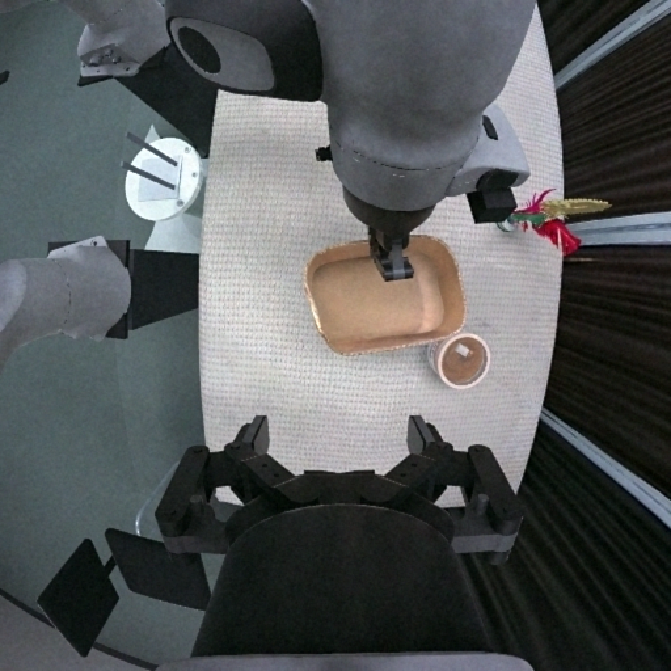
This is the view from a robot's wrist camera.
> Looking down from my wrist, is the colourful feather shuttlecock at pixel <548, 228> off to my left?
No
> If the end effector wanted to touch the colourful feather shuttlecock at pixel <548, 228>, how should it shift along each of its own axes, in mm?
Right 275 mm / up 160 mm / forward 197 mm
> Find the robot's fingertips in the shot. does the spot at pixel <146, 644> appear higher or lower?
Lower
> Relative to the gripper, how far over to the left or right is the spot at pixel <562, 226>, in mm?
Right 282 mm
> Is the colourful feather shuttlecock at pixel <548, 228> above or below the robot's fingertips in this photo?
Above
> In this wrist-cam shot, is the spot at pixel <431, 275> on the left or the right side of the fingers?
Right
